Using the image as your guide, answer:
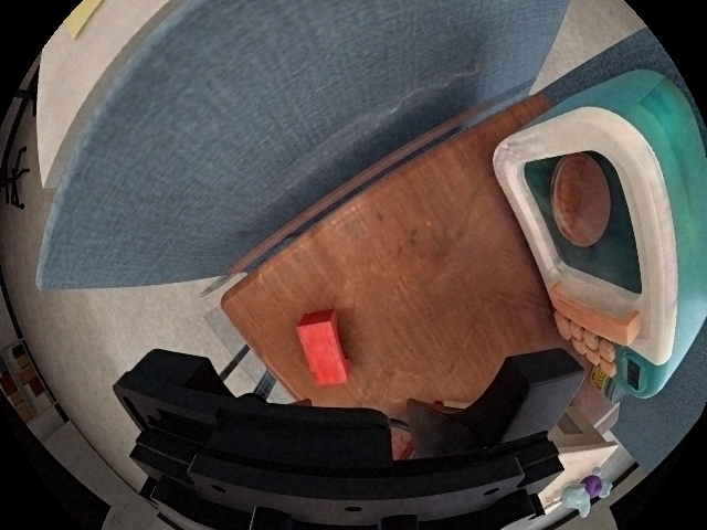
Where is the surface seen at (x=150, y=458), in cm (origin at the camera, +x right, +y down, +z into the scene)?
(-3.7, 3.6, 2.8)

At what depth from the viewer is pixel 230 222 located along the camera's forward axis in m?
0.23

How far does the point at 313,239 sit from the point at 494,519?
209mm

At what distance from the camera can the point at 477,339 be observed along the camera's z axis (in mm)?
224

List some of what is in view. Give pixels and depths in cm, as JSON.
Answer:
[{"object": "teal toy microwave", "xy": [643, 213], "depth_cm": 6.0}]

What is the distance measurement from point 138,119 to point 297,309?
0.629 ft

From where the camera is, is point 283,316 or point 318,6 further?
point 283,316

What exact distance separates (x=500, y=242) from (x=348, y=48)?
7.70 inches

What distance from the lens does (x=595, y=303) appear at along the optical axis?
131 mm

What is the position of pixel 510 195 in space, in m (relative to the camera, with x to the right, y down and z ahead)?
(0.124, -0.055, 0.176)

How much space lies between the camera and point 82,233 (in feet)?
0.35

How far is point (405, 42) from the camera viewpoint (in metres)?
0.14

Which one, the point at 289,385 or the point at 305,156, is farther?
the point at 289,385

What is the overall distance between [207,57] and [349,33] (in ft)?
0.29

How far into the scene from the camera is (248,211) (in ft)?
0.78

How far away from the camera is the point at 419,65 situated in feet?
0.57

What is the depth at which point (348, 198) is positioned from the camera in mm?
383

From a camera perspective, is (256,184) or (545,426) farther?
(256,184)
